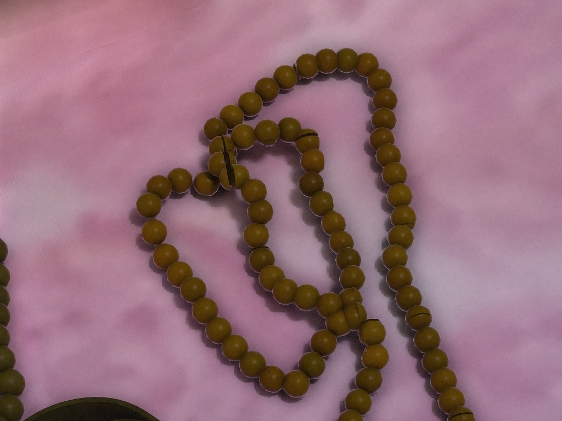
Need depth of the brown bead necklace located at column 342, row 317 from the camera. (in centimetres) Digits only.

54.6

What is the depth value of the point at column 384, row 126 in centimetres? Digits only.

58.2

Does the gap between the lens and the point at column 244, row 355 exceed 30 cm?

yes

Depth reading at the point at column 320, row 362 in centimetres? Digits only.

54.2

